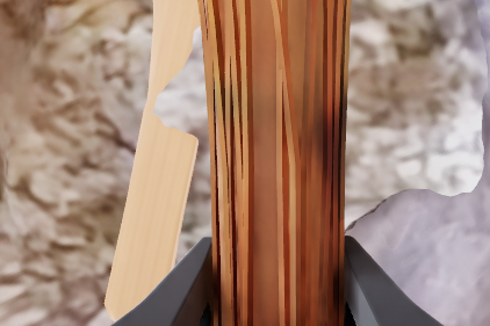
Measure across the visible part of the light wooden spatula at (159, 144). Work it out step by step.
Real size ≈ 2.4 cm
Opposite edges: (138, 141), (197, 150)
Apparent size = √((197 - 138)² + (150 - 141)²) = 60 px
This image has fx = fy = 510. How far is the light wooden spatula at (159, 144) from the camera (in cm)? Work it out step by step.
Distance from the camera = focal length × real size / apparent size = 510 × 2.4 / 60 = 20.4 cm
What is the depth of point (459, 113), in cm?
21.9
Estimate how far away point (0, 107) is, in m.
0.22
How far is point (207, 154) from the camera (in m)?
0.21
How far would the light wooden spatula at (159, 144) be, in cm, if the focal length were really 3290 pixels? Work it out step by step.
Distance from the camera = focal length × real size / apparent size = 3290 × 2.4 / 60 = 131.6 cm
